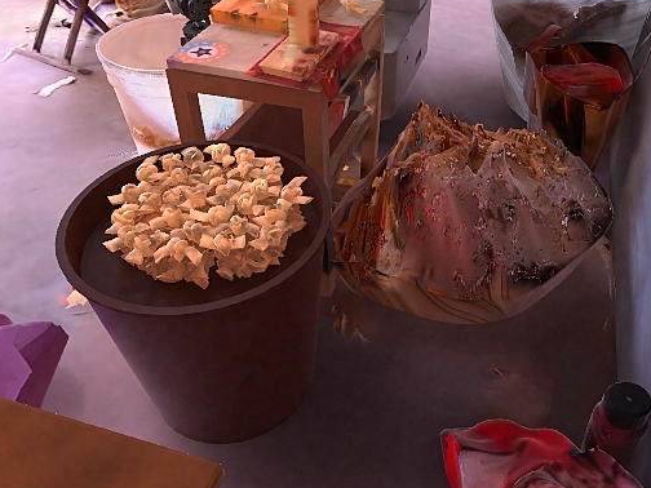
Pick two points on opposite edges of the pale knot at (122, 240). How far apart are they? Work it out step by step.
True span ≈ 5.3 cm
Endpoints: (111, 251), (143, 223)
Span in pixels = √((143 - 111)² + (251 - 223)²) = 43 px
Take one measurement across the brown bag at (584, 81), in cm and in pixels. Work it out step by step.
True span ≈ 25.7 cm
Endpoints: (525, 55), (627, 101)
Span in pixels = √((627 - 525)² + (101 - 55)²) = 112 px
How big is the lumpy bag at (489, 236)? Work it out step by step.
True span ≈ 49.1 cm
Endpoints: (400, 309), (582, 160)
Span in pixels = √((582 - 400)² + (309 - 160)²) = 235 px
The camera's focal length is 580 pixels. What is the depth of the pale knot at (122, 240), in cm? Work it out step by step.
Depth = focal length · true span / span in pixels = 580 · 5.3 / 43 = 71.5 cm
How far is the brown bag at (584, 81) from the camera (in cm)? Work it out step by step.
Depth = focal length · true span / span in pixels = 580 · 25.7 / 112 = 133.1 cm
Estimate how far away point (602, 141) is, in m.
1.341
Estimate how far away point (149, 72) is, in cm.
106.7
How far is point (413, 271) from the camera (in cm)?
102.0
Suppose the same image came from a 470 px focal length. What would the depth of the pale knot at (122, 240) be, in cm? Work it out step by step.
Depth = focal length · true span / span in pixels = 470 · 5.3 / 43 = 57.9 cm
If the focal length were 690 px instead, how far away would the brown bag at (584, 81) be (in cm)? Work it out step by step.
Depth = focal length · true span / span in pixels = 690 · 25.7 / 112 = 158.3 cm
